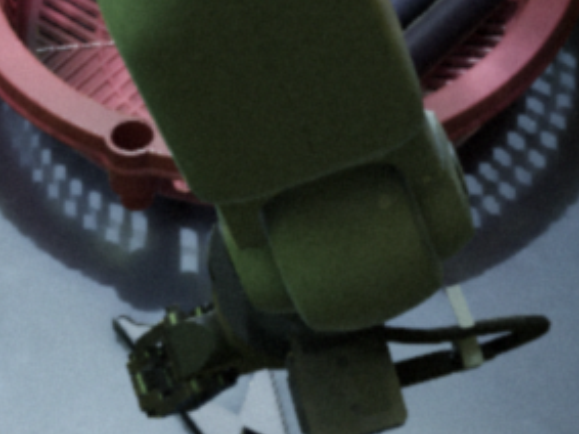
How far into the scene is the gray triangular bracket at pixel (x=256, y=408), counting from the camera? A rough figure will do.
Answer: 2.4 meters
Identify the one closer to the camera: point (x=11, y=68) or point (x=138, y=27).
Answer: point (x=138, y=27)
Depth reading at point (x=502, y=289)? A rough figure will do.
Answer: 2.5 meters
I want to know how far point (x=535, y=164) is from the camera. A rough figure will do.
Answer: 2.5 meters
